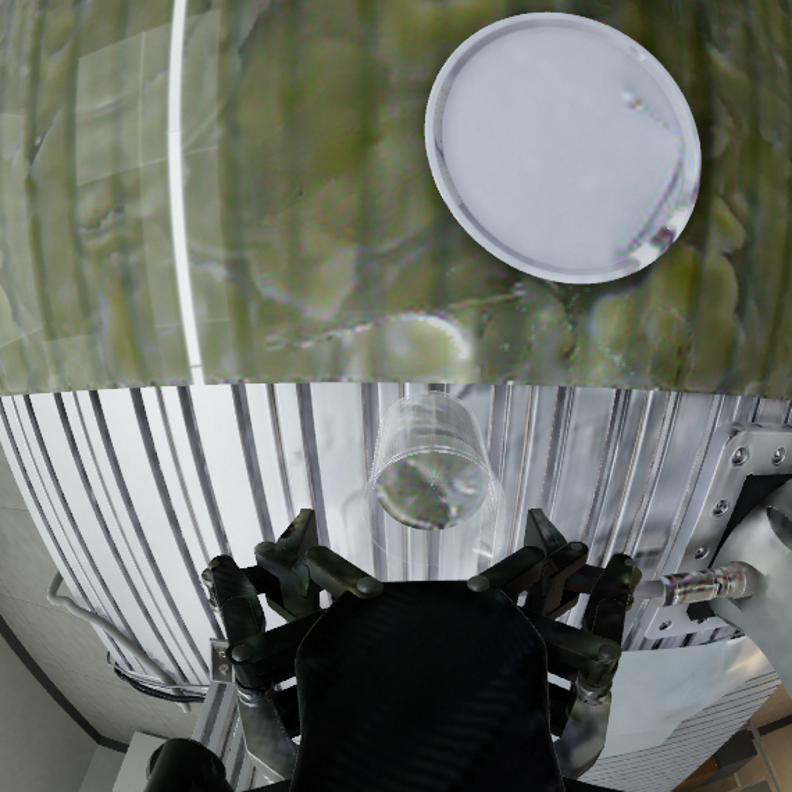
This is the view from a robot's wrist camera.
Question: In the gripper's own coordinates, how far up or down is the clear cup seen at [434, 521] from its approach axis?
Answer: Down by 17 millimeters.

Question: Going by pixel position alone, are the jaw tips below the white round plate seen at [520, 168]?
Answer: Yes.

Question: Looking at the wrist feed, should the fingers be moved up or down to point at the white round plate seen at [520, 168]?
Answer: Up.

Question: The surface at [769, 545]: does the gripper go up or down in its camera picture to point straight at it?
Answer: Down.

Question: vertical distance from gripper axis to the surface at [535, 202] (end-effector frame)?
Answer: Up by 152 millimeters.

